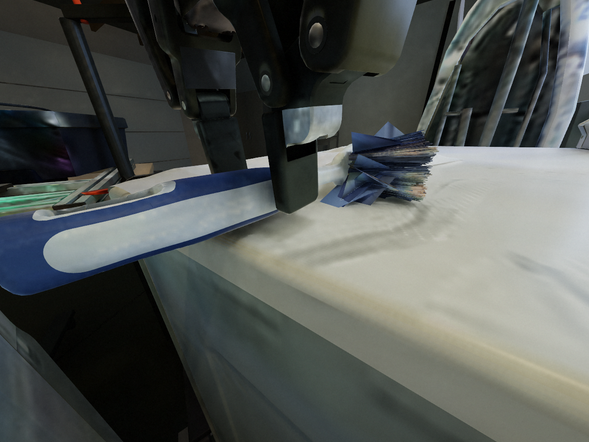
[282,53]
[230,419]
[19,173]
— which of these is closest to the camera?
[282,53]

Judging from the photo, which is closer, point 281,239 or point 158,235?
point 158,235

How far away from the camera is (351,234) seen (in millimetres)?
88

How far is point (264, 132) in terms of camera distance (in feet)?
0.217

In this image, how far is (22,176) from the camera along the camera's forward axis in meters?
0.448

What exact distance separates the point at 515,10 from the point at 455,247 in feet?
3.675

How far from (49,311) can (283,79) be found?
79.36 inches

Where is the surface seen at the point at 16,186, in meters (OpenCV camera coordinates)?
(-0.621, -0.076, 0.433)

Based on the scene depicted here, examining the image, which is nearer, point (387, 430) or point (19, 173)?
point (387, 430)

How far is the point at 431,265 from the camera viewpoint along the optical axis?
0.066 meters

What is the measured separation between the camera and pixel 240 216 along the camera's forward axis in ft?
0.251

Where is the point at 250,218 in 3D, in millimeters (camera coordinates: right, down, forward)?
(-18, -1, 81)

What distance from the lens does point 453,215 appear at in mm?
109

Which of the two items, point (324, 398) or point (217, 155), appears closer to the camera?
point (324, 398)

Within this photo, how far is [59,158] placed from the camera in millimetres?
471

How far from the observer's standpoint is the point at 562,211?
0.115m

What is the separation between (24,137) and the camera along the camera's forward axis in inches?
16.82

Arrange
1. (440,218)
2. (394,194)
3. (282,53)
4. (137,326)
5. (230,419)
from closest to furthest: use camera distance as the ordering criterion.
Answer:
1. (282,53)
2. (440,218)
3. (394,194)
4. (230,419)
5. (137,326)

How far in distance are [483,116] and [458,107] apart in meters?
0.097

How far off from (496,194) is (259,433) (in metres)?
0.295

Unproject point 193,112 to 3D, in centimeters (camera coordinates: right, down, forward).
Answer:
(-5.0, -5.5, 9.7)

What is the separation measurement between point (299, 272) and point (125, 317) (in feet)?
5.237

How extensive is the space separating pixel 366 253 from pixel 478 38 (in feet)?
3.673
